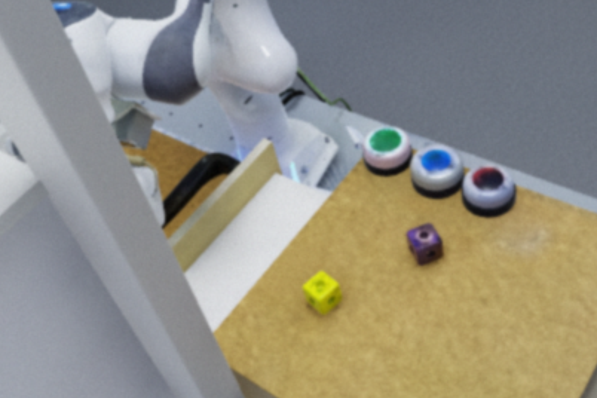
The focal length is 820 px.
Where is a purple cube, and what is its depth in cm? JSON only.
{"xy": [425, 238], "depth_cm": 101.2}
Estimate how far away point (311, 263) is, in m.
1.048
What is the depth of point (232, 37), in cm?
140.4
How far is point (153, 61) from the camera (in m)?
0.934
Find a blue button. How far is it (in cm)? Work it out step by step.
Position in the image: (437, 184)
Edge pixels: (437, 144), (437, 198)
Size in the image = 198 − 144 = 54 px
True size ≈ 7.5 cm
Depth = focal length × true size / size in the image = 820 × 7.5 / 54 = 113.9 cm
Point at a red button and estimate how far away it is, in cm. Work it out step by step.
Position in the image: (474, 201)
Edge pixels: (462, 191), (516, 191)
Size in the image = 516 − 462 = 54 px
True size ≈ 6.9 cm
Depth = focal length × true size / size in the image = 820 × 6.9 / 54 = 104.8 cm
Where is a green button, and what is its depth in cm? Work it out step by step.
Position in the image: (380, 161)
Edge pixels: (362, 151), (412, 151)
Size in the image = 412 − 362 = 50 px
True size ≈ 7.0 cm
Depth = focal length × true size / size in the image = 820 × 7.0 / 50 = 114.8 cm
